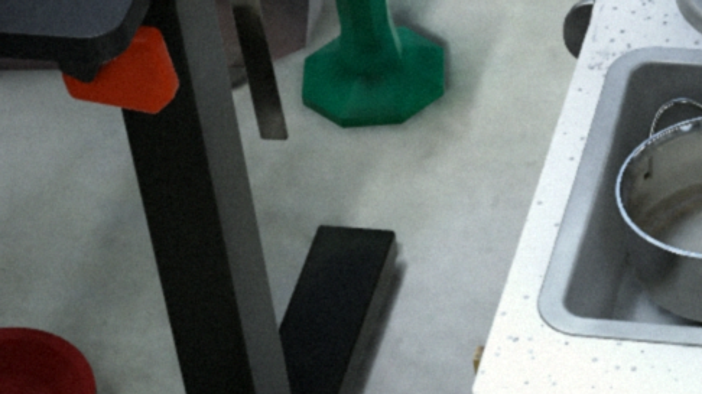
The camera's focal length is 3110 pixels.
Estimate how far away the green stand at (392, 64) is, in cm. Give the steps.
Real span: about 12.7 cm
Endpoints: (305, 64), (444, 64)
Span in the image = 444 - 305 = 139 px
Distance from the camera = focal length * real span / span in the image = 3110 * 12.7 / 139 = 284.2 cm
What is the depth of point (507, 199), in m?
2.668
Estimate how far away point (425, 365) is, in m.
2.526
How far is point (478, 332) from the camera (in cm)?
254.8
